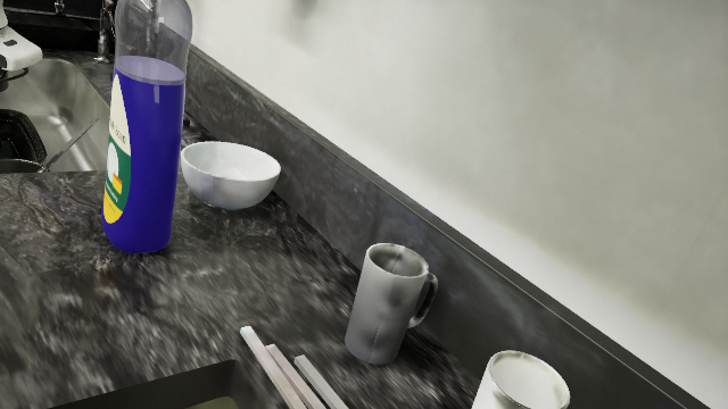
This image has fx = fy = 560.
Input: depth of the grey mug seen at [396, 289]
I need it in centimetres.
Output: 45.1
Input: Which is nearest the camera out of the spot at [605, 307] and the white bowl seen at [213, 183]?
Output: spot at [605, 307]
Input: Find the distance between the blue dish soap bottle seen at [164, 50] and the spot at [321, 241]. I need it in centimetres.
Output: 28.5
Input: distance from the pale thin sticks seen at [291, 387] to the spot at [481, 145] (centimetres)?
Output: 26.4
